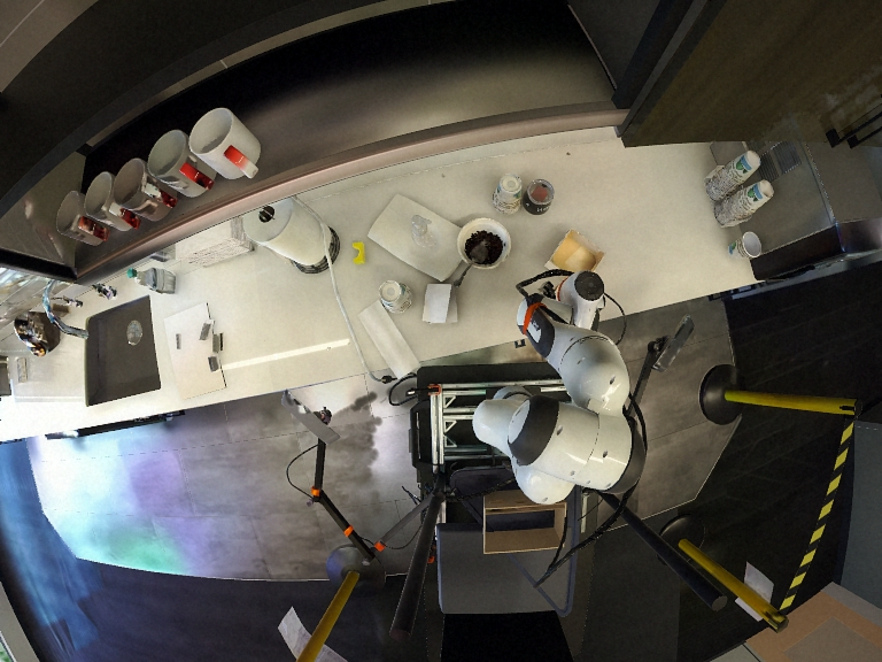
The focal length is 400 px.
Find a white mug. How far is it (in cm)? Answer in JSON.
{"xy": [175, 158], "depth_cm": 51.7}
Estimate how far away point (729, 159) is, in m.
1.08
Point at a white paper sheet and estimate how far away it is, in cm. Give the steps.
Pixel: (399, 349)
Opposite edges: (367, 307), (409, 372)
Span in the image = sqrt((409 - 367)^2 + (372 - 307)^2) = 77 px
Actual span ≈ 23.3 cm
Distance from the camera = focal length * actual span / span in the image = 400 * 23.3 / 77 = 121.0 cm
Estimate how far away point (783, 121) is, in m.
0.47
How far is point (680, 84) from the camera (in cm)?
38.8
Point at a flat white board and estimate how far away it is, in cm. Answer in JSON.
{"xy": [182, 329], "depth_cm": 123.6}
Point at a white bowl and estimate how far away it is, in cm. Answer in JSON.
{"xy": [476, 226], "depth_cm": 115.9}
